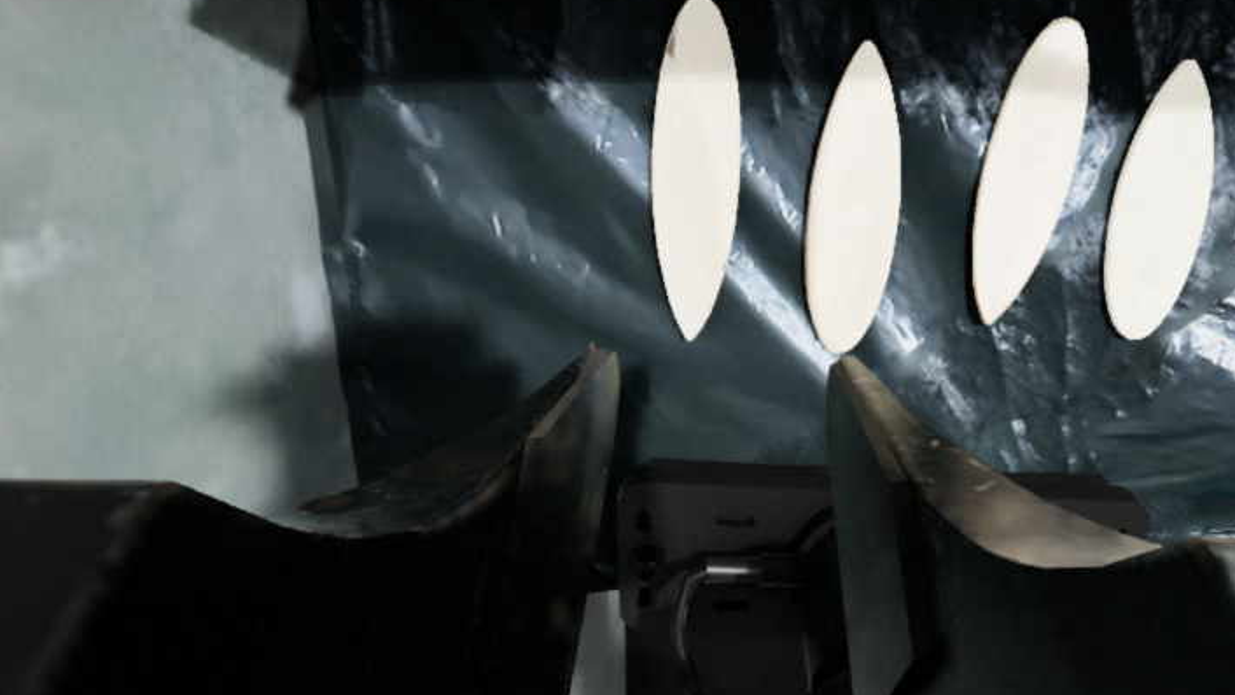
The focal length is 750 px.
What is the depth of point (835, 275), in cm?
26.8
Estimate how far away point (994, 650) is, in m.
0.063
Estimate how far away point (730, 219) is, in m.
0.262
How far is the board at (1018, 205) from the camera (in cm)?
24.8
